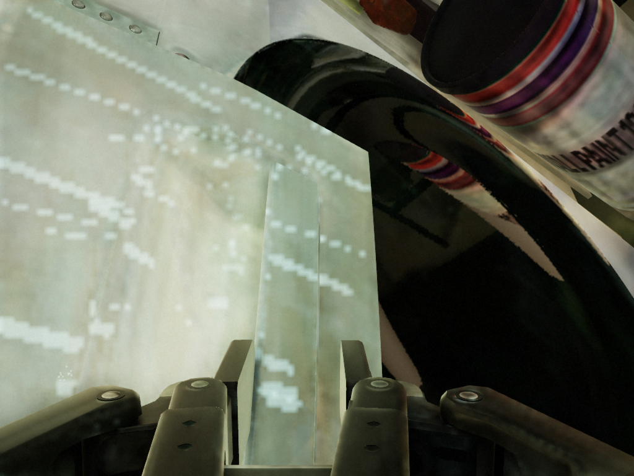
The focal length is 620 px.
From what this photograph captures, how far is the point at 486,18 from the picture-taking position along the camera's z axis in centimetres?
90.7

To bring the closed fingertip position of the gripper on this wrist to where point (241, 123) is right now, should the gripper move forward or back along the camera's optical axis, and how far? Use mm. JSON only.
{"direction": "forward", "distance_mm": 53}

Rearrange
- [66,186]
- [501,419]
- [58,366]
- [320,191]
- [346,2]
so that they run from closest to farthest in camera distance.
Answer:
[501,419], [58,366], [66,186], [320,191], [346,2]

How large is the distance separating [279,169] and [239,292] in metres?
0.050

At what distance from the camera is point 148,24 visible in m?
0.464

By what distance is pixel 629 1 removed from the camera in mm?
1411

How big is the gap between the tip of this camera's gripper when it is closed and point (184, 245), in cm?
5.7

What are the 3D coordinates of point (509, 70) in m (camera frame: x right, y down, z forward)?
(0.261, -0.227, 0.845)

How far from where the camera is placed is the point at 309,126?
10.37 inches

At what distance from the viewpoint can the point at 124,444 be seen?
0.420 ft

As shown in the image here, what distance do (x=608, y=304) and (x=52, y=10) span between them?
0.628 meters

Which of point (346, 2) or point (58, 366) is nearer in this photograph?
point (58, 366)

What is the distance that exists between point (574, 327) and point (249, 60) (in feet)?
1.289

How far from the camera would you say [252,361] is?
17.8 cm

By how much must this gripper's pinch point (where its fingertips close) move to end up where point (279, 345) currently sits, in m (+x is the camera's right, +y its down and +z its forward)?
(-0.006, -0.007, 0.006)

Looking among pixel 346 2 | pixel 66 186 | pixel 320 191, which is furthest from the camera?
pixel 346 2

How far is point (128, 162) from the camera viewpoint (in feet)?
0.650

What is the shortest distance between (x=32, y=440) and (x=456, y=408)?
8.1 cm

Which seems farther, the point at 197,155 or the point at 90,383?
the point at 197,155

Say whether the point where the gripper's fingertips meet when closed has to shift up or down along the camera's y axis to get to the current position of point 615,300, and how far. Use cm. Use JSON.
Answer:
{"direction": "down", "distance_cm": 2.9}

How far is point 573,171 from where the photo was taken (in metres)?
1.034

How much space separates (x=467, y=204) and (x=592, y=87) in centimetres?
40.7

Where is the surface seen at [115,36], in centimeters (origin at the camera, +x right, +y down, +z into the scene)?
(-7.4, -7.4, 22.9)

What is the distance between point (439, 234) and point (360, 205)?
286mm

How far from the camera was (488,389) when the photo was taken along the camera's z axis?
136mm

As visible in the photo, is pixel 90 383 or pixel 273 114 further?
pixel 273 114

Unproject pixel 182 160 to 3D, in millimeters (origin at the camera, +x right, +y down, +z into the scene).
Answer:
(-47, -27, 219)
